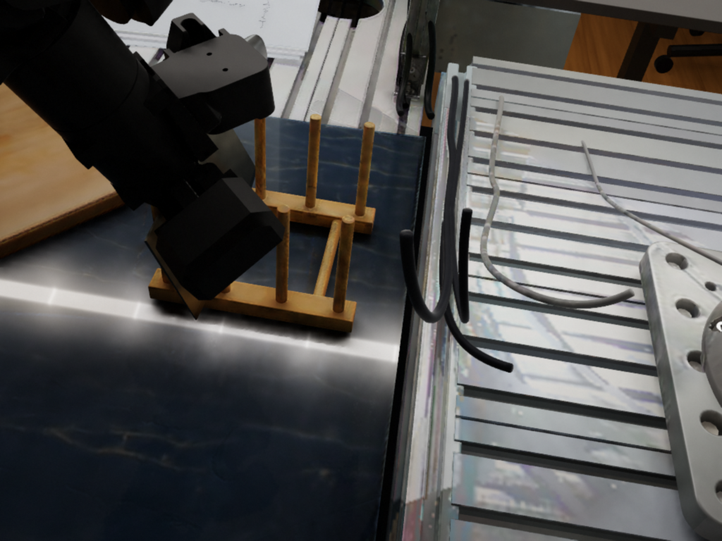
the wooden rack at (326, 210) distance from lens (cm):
61
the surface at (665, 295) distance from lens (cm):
48
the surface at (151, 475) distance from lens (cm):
44
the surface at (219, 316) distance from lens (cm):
54
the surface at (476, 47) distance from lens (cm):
110
